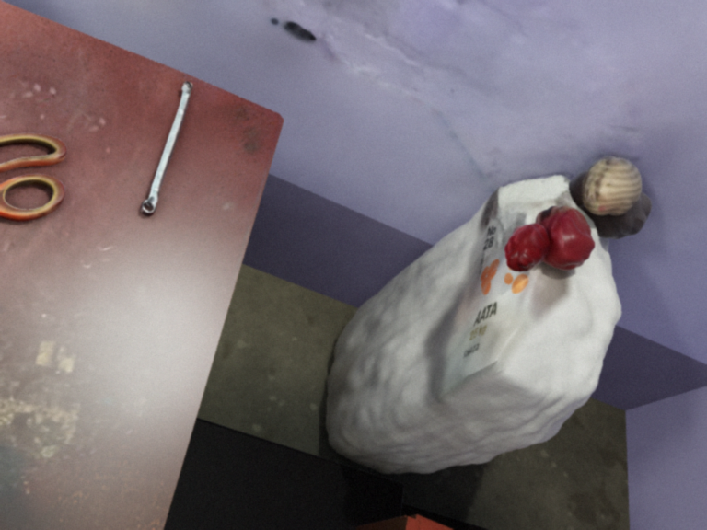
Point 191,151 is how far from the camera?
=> approx. 90 centimetres
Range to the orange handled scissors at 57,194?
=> approx. 78 centimetres
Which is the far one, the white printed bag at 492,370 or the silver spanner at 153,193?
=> the white printed bag
